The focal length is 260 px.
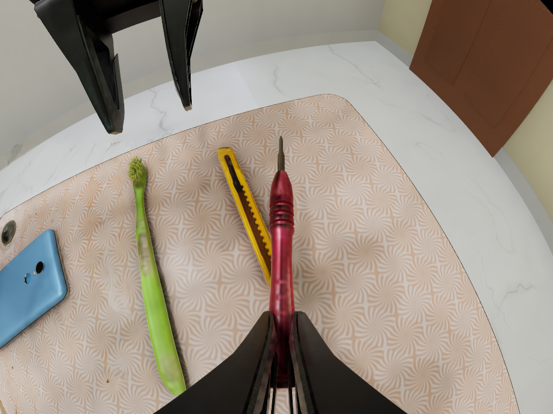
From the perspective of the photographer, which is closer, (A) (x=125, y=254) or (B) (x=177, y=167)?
(A) (x=125, y=254)

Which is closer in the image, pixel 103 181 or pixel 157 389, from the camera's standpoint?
pixel 157 389

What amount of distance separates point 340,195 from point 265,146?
79 millimetres

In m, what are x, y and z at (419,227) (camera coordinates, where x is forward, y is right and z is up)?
(0.188, 0.116, -0.016)

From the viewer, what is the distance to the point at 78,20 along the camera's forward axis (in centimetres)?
6.9

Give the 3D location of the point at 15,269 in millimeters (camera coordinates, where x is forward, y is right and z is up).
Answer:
(152, -247, -59)

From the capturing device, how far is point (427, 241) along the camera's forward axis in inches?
7.15

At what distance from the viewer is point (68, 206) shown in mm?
196

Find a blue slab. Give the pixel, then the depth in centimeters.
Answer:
[13, 296], 14.0 centimeters

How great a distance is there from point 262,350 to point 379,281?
0.132 metres

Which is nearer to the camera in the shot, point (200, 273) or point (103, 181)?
point (200, 273)

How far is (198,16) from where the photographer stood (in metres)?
0.121

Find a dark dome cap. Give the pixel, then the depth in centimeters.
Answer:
[10, 229], 17.7 centimeters

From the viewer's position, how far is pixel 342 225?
189mm

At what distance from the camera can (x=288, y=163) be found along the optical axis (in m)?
0.217

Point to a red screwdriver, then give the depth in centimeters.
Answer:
[282, 240], 10.5 centimeters

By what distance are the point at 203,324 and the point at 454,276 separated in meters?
0.190

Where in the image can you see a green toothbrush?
[160,317]

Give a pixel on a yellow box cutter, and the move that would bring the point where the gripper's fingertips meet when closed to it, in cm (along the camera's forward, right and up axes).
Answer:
(258, 246), offset (8.1, -1.4, 1.8)

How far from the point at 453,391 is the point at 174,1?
28.3cm

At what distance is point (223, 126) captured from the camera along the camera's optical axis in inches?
9.45

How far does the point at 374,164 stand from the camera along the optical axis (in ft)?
0.715
